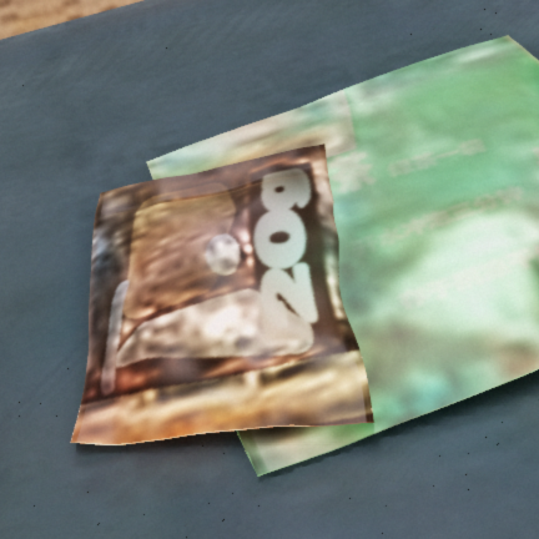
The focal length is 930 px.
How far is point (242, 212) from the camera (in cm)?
18.2
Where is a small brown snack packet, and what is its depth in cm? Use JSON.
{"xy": [235, 280], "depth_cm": 16.7}
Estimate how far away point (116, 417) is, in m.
0.16
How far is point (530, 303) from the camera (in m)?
0.15
